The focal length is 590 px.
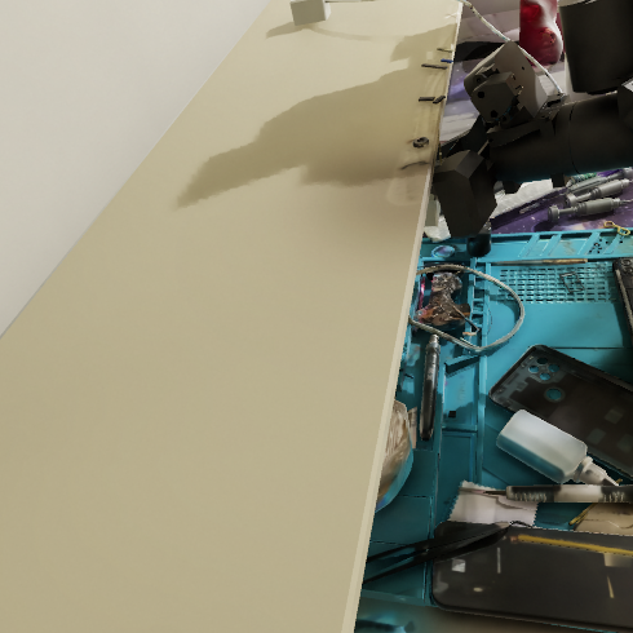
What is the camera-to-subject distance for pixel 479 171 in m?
0.48

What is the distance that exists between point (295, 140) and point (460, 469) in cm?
31.5

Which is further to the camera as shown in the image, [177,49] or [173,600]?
[177,49]

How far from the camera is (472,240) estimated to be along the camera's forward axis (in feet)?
2.13

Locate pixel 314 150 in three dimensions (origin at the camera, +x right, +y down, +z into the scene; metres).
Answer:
(-0.002, -0.139, 0.505)

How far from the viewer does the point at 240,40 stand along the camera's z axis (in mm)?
779

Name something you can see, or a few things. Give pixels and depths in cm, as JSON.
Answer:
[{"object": "opened phone", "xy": [618, 592], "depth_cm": 37.1}, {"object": "screwdriver", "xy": [609, 495], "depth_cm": 41.6}, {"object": "white dispensing bottle", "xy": [553, 452], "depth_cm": 44.4}, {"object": "black tweezers", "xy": [438, 545], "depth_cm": 40.9}]

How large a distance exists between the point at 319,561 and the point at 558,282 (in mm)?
462

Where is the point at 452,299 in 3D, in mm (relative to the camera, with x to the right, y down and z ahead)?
(141, -17, 616)

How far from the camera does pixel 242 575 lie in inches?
9.30

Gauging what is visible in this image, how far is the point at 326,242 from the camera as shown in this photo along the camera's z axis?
401 millimetres

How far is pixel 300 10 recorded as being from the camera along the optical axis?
75.8 cm

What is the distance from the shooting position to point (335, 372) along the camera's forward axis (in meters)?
0.31

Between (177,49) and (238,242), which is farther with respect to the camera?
(177,49)

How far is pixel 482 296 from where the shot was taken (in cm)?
61.1

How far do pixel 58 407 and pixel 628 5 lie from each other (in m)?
0.45

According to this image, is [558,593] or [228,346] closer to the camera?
[228,346]

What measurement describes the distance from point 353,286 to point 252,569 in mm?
181
